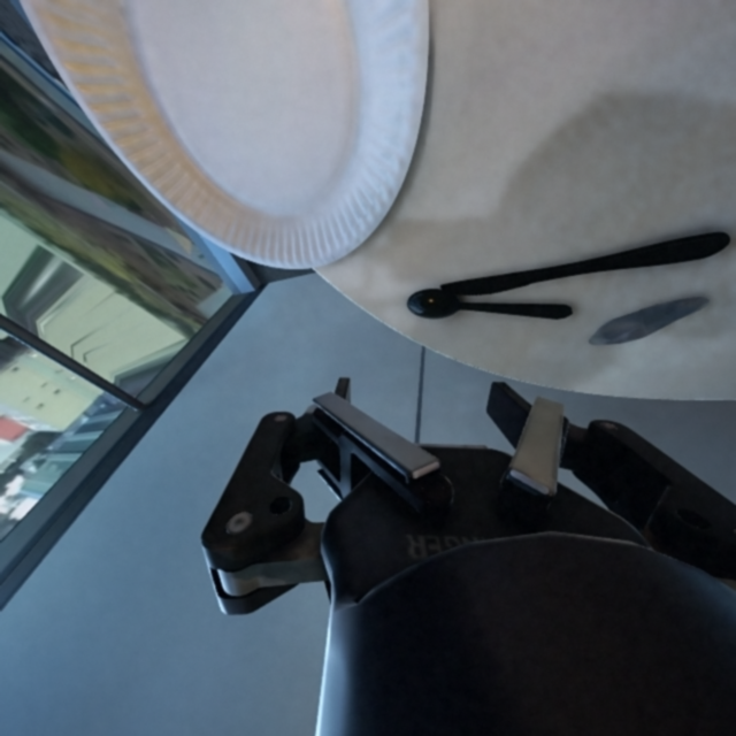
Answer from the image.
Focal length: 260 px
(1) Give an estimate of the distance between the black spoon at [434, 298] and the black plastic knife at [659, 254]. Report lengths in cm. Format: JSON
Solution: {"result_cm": 16.1}
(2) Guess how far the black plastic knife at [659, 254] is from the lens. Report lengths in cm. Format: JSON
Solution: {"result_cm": 18.6}
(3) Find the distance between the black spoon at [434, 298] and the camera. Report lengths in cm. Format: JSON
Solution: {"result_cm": 24.3}
